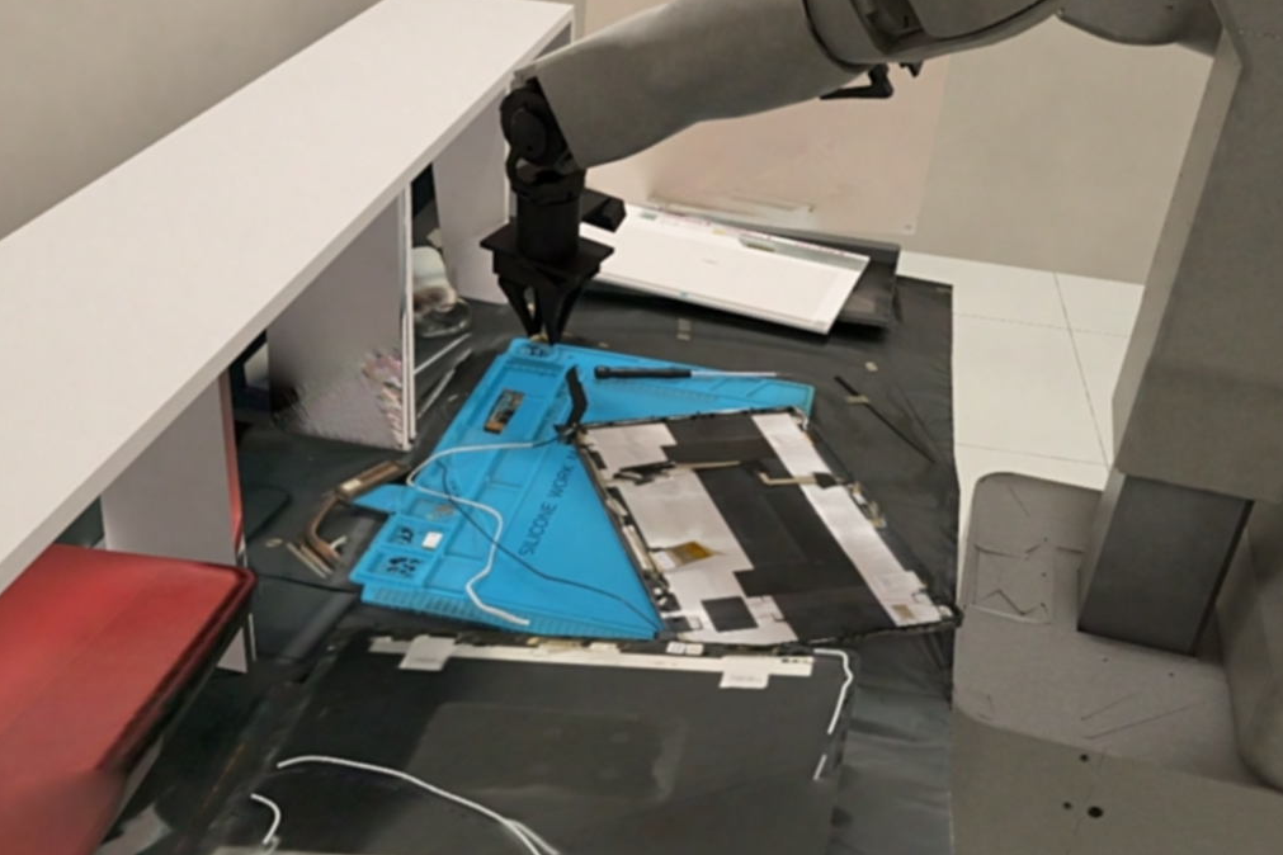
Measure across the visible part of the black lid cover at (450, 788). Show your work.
Actual size ≈ 34.3 cm
Edge pixels: (246, 770), (829, 822)
Size in the image = sqrt((829 - 246)^2 + (822 - 770)^2) = 585 px
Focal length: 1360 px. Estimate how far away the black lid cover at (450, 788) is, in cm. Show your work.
Depth = focal length * actual size / size in the image = 1360 * 34.3 / 585 = 79.7 cm
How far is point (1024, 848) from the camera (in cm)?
137.1
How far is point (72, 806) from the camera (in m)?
0.684
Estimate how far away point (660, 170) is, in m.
1.629
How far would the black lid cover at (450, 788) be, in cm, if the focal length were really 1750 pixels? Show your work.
Depth = focal length * actual size / size in the image = 1750 * 34.3 / 585 = 102.6 cm
